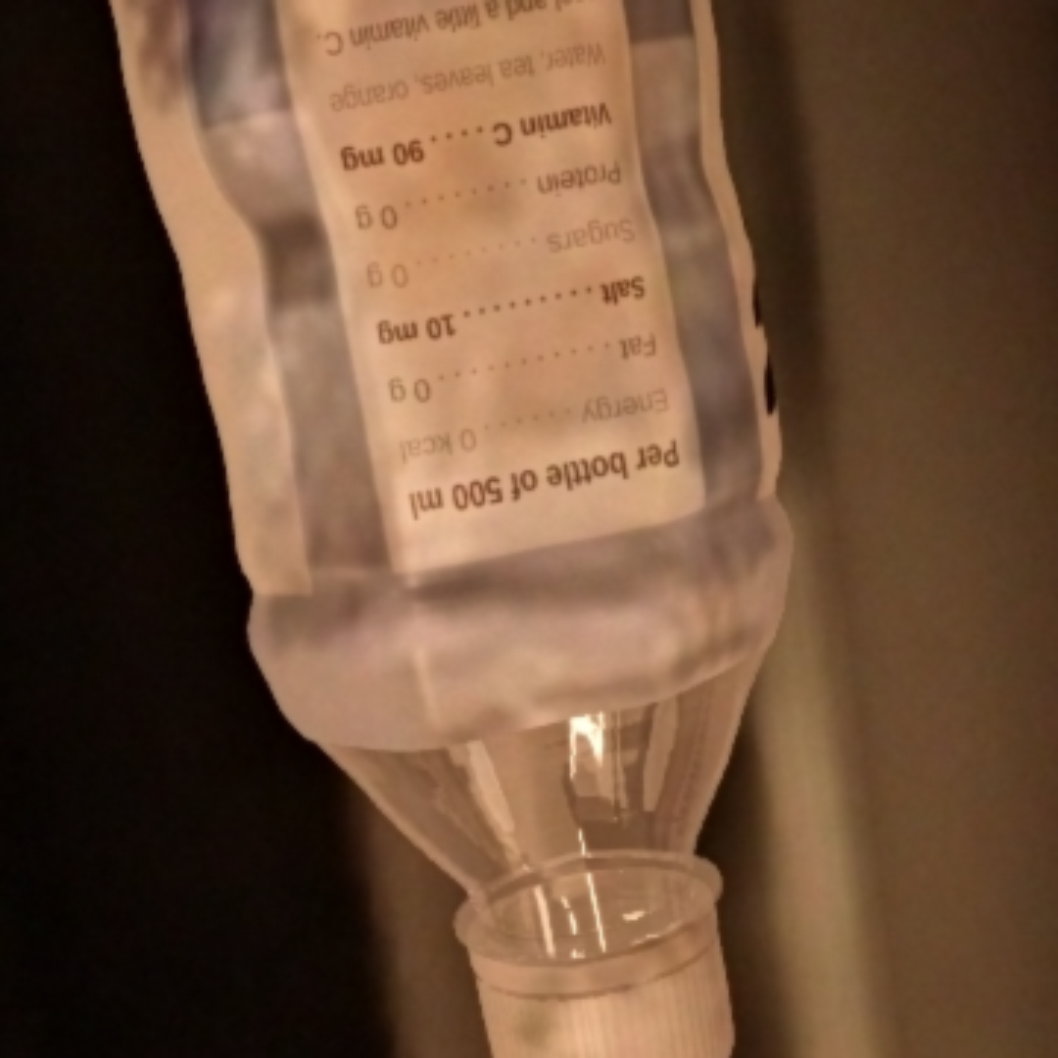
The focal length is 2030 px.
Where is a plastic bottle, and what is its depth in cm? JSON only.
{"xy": [539, 374], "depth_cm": 20.3}
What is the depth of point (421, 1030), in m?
0.283
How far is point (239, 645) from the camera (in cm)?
27.5
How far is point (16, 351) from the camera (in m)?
0.270
